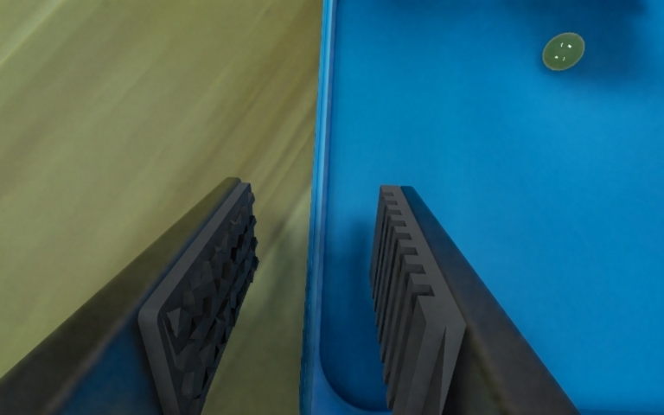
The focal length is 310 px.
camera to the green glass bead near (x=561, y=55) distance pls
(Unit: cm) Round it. 13 centimeters.
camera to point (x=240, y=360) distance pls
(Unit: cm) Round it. 11 centimeters.
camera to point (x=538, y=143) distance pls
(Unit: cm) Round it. 13 centimeters.
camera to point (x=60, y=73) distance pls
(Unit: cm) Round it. 14 centimeters.
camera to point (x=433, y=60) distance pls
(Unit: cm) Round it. 14 centimeters.
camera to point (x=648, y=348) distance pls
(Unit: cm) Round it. 11 centimeters.
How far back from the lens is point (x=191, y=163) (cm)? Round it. 13 centimeters.
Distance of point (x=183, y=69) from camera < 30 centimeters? Yes.
